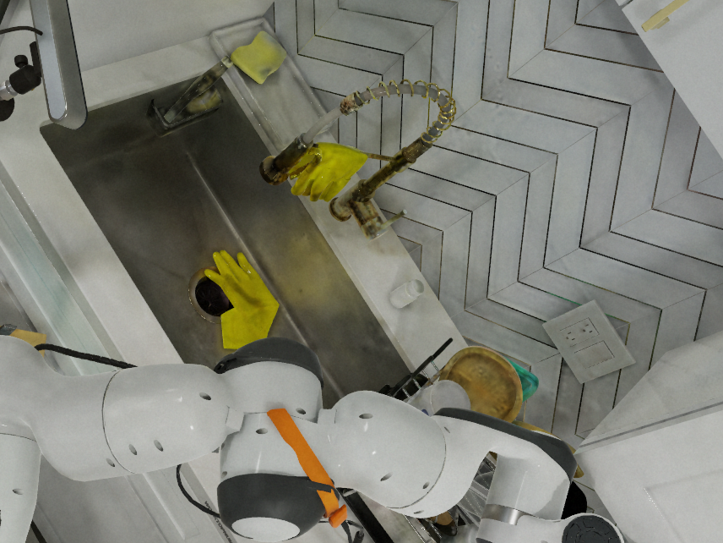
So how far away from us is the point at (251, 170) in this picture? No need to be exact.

That's 1.7 meters.

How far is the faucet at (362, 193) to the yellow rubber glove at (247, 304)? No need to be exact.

approx 0.3 meters

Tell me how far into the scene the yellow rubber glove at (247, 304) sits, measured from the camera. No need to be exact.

The yellow rubber glove at (247, 304) sits about 1.8 meters away.

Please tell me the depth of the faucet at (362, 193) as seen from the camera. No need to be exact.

I'd estimate 1.6 meters.

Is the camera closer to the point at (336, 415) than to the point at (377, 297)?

Yes.

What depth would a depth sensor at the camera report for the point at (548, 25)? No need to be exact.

1.4 meters, roughly.

